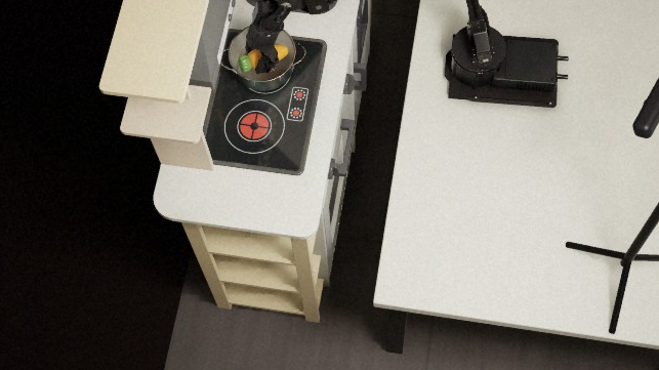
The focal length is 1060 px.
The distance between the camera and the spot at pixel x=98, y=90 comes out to 8.4 ft.
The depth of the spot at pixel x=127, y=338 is 7.6 ft.
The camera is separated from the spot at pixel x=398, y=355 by 7.5 ft.
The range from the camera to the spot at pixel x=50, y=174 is 8.1 ft.
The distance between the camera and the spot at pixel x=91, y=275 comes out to 7.8 ft.
